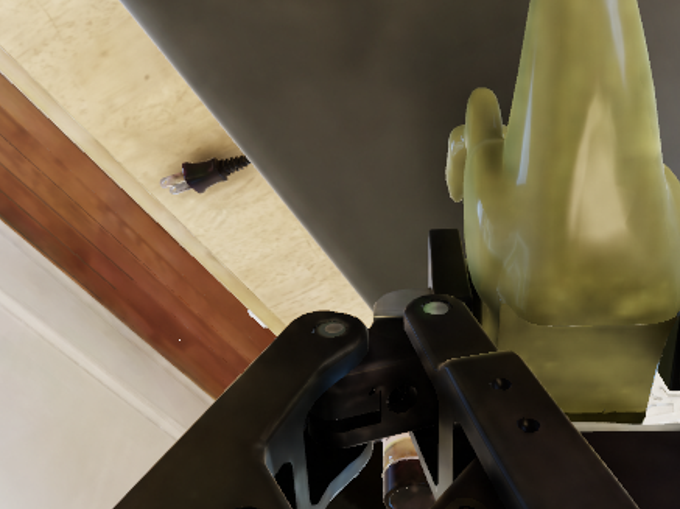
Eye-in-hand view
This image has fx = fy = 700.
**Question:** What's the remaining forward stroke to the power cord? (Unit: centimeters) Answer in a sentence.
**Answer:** The power cord is 25.2 centimeters ahead.

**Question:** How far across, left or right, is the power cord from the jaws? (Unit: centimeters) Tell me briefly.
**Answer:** Estimate: 14.8 centimeters left.

